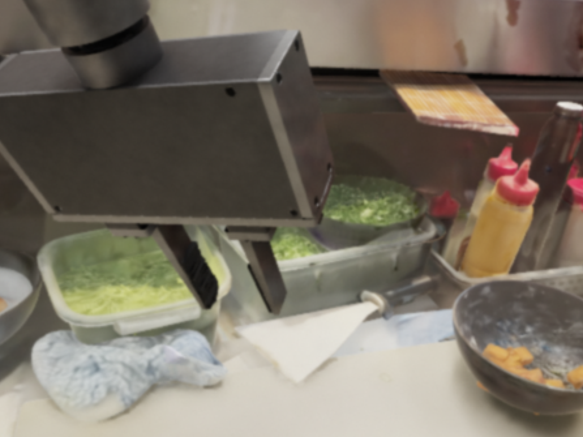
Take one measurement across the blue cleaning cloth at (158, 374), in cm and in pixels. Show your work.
True span ~ 16.4 cm
Edge pixels: (36, 376), (226, 374)
Span in pixels = sqrt((226 - 36)**2 + (376 - 374)**2) = 190 px
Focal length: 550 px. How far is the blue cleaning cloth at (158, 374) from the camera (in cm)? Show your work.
Depth = focal length * true span / span in pixels = 550 * 16.4 / 190 = 47.5 cm
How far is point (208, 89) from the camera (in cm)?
23.0
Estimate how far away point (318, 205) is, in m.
0.281
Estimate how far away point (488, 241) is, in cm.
63.7
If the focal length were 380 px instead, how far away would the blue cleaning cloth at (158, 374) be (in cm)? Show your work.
Depth = focal length * true span / span in pixels = 380 * 16.4 / 190 = 32.8 cm
